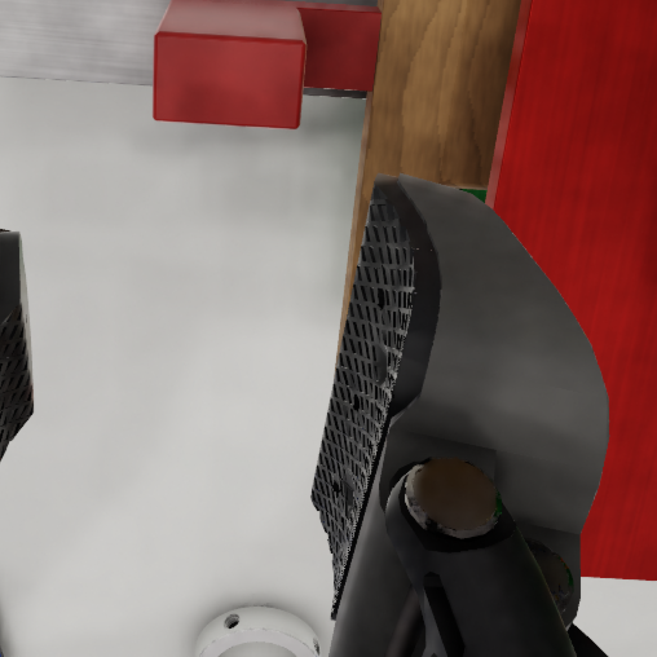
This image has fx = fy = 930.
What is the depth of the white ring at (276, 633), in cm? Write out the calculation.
Actual size ≈ 4.2 cm
Edge pixels: (201, 631), (314, 631)
Apparent size = 314 - 201 = 113 px
Distance from the camera = focal length × actual size / apparent size = 930 × 4.2 / 113 = 34.6 cm
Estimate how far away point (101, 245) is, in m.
0.288
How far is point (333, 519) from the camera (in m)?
0.129
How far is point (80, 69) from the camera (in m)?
0.198
